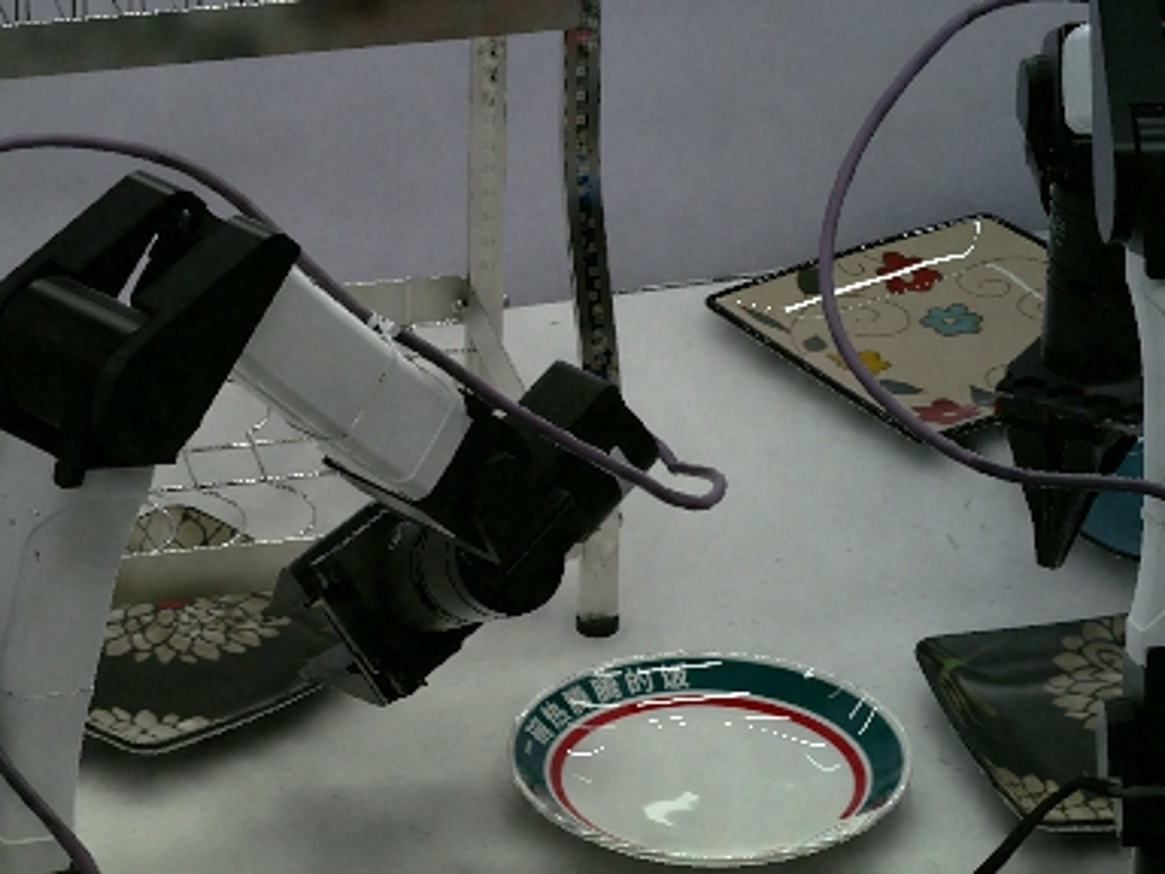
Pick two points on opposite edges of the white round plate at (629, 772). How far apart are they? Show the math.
Physical span ~ 20.5 cm
Opposite edges: (507, 757), (913, 757)
Apparent span = 913 - 507 = 406 px
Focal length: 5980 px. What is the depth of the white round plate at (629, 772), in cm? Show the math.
Distance from the camera = focal length * physical span / apparent span = 5980 * 20.5 / 406 = 301.9 cm
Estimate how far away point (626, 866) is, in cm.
296.8
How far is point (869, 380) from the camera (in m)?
2.775
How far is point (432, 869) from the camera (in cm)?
296.5
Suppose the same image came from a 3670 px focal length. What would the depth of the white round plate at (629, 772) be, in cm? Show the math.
Distance from the camera = focal length * physical span / apparent span = 3670 * 20.5 / 406 = 185.3 cm
